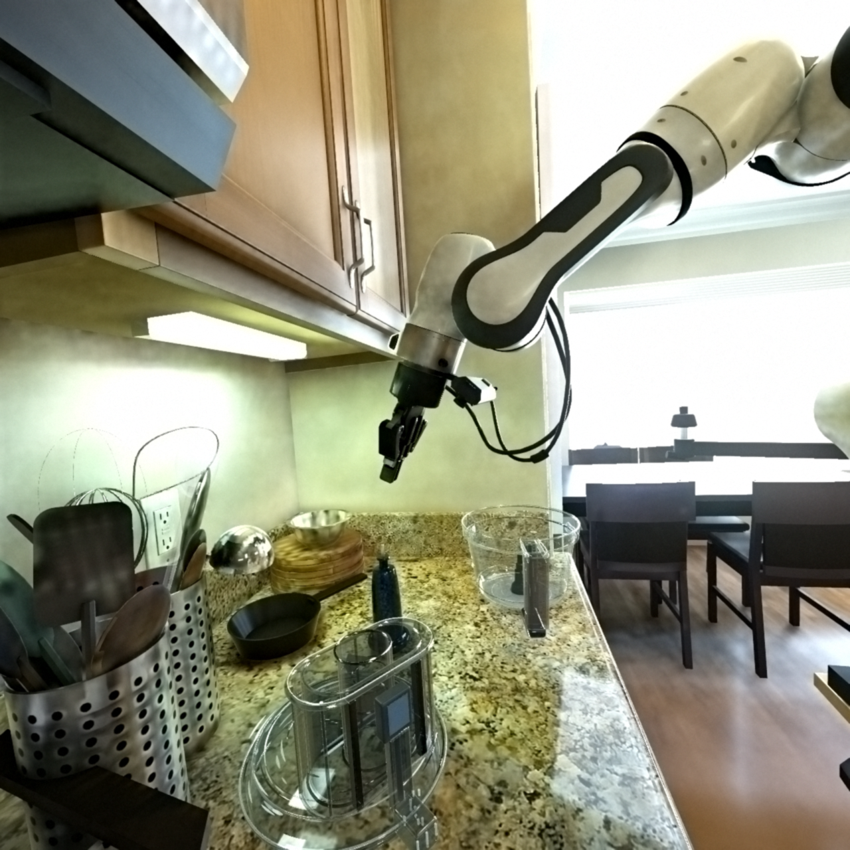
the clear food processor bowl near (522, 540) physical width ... 170 millimetres
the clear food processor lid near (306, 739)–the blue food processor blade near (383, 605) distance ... 269 millimetres
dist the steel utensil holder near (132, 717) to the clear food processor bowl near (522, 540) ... 510 millimetres
